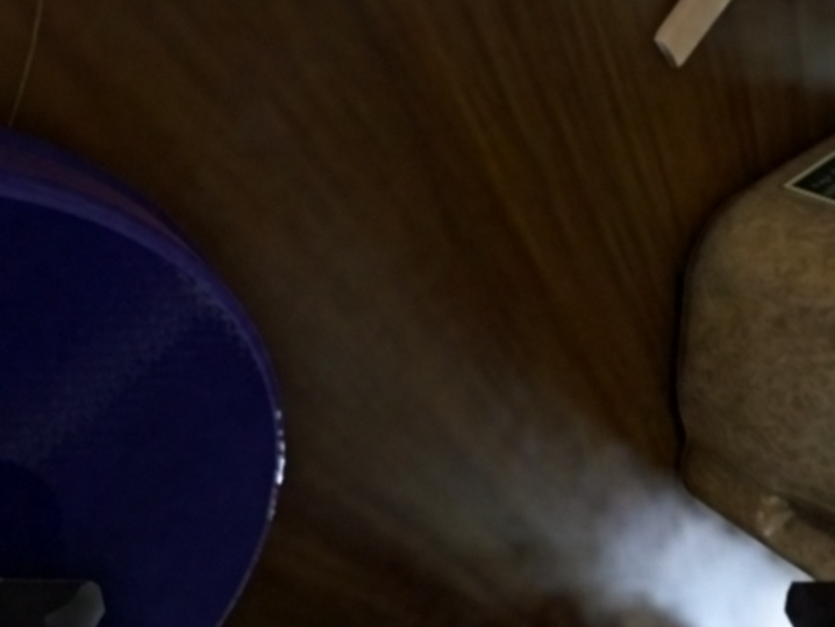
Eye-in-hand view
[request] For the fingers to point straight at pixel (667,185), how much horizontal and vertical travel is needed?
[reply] 4.7 cm right / 3.2 cm up
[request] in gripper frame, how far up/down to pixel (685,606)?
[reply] 13.2 cm down
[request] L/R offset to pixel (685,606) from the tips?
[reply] 8.2 cm right
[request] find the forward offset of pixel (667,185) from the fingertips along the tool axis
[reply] 9.7 cm
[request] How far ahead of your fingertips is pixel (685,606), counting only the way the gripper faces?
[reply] 16.1 cm
